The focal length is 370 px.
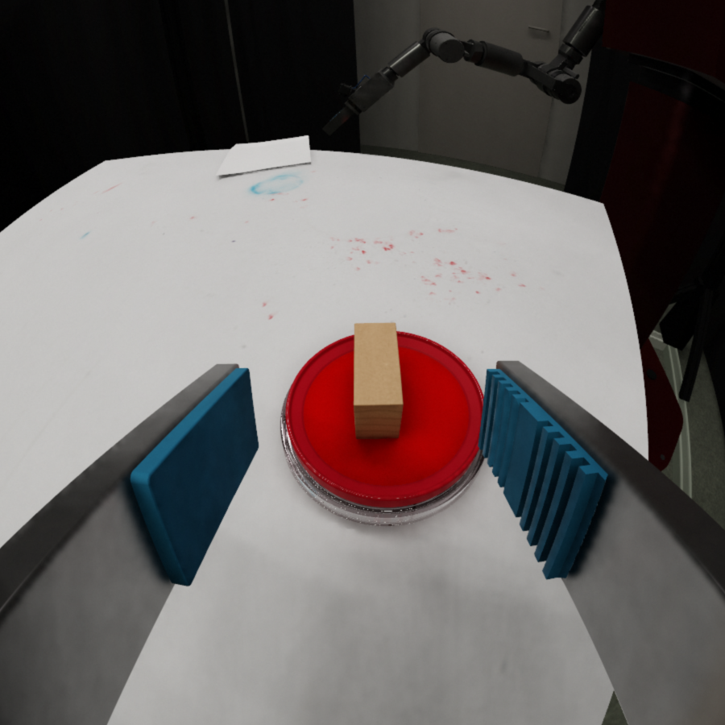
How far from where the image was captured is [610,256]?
225 mm

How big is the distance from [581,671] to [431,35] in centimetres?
84.1

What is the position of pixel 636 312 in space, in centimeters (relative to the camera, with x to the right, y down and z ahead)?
(44.4, -8.2, 48.0)

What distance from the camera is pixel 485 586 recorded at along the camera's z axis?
102 mm

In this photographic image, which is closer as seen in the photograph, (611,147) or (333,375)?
(333,375)

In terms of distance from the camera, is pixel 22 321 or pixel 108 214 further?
pixel 108 214

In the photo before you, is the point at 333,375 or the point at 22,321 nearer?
the point at 333,375

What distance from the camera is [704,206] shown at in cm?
31.8

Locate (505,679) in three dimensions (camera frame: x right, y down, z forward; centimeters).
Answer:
(4.7, 10.0, 8.0)

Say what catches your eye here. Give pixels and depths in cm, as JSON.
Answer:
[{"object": "wooden block stamp", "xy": [380, 400], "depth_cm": 10.9}]

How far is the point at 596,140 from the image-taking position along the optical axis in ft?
4.090

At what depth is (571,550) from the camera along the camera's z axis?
4.3 centimetres

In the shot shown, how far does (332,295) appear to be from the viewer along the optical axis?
20.0cm

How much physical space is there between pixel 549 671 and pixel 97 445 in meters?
0.206

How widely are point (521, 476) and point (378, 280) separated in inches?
6.43

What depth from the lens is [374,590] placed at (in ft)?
0.343

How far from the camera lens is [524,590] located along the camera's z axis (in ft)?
0.327
